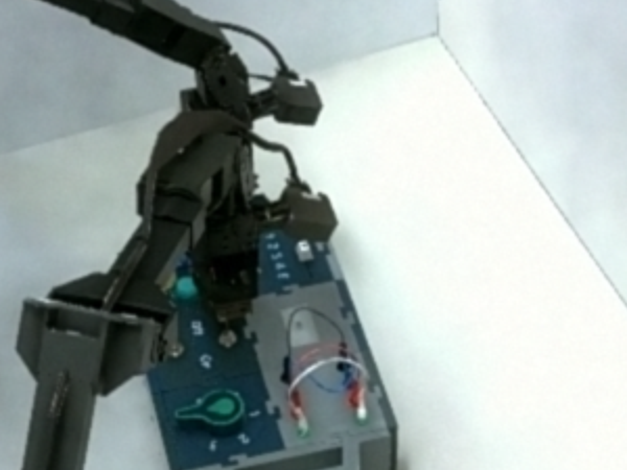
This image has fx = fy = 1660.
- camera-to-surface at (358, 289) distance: 1.81 metres
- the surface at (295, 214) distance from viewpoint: 1.56 metres
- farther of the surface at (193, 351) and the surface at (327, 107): The surface at (327, 107)
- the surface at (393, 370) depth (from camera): 1.73 metres
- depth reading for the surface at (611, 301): 1.79 metres
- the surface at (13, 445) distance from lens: 1.67 metres
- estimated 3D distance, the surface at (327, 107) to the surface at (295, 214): 0.48 metres
